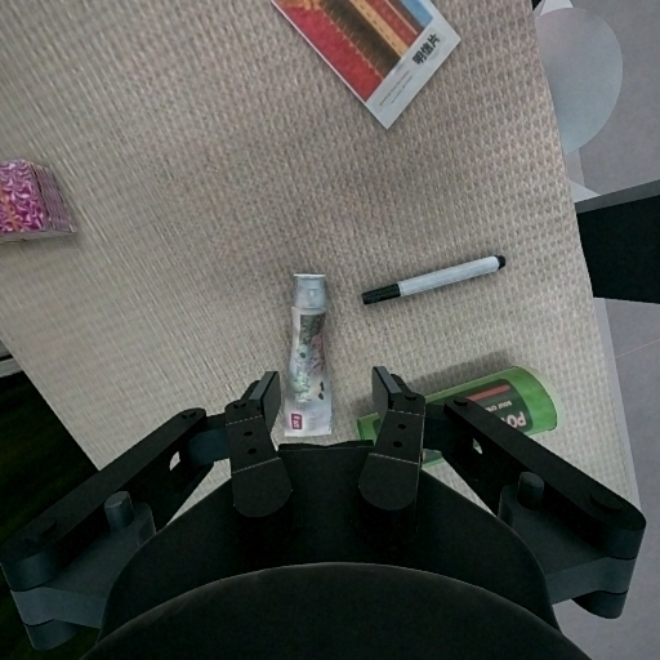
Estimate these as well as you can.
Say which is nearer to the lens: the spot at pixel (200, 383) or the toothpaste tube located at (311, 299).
The toothpaste tube located at (311, 299).
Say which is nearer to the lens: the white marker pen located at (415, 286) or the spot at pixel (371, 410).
The white marker pen located at (415, 286).
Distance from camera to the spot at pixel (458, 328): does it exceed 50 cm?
No.
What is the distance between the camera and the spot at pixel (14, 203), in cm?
23.4 cm.
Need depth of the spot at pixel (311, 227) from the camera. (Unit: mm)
263 mm.
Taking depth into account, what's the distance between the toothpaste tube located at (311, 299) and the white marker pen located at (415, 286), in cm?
10.6 cm.
